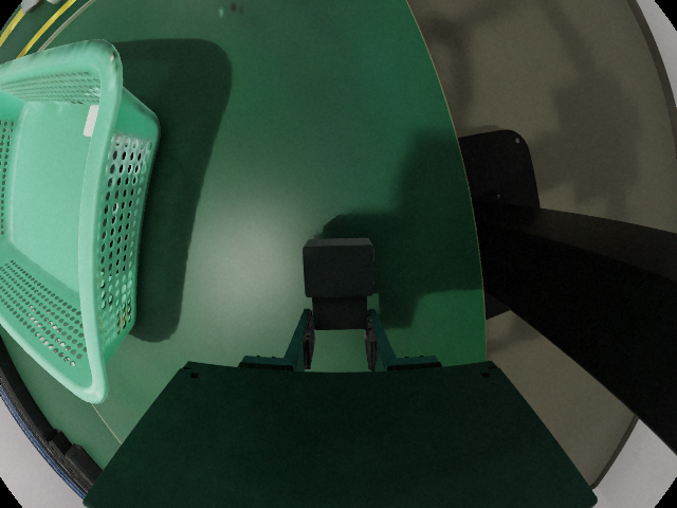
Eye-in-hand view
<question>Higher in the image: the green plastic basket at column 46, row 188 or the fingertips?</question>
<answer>the green plastic basket at column 46, row 188</answer>
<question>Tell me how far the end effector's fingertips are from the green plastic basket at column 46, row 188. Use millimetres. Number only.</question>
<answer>409</answer>
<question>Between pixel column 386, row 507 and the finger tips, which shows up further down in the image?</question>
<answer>pixel column 386, row 507</answer>
